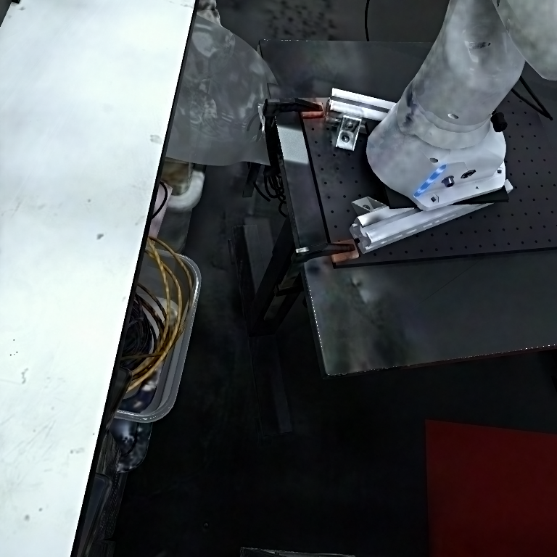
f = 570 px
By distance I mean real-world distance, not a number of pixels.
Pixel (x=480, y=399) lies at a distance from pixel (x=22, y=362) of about 135.3 centimetres.
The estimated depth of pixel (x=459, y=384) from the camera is 162.9 centimetres.
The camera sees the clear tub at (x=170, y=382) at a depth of 88.6 centimetres.
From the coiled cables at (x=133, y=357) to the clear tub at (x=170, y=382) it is 7.5 centimetres.
